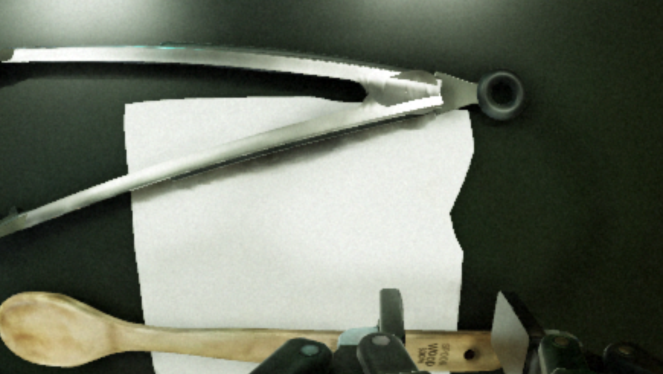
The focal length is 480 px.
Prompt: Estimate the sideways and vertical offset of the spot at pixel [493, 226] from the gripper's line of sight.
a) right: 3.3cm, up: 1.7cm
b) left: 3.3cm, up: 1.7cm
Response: a

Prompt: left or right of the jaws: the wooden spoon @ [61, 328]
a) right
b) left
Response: b

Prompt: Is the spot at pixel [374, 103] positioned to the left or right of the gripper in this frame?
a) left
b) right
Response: a

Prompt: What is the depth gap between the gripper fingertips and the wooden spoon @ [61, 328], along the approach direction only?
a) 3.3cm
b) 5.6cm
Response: b

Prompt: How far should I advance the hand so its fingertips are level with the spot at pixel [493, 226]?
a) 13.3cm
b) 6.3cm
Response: b

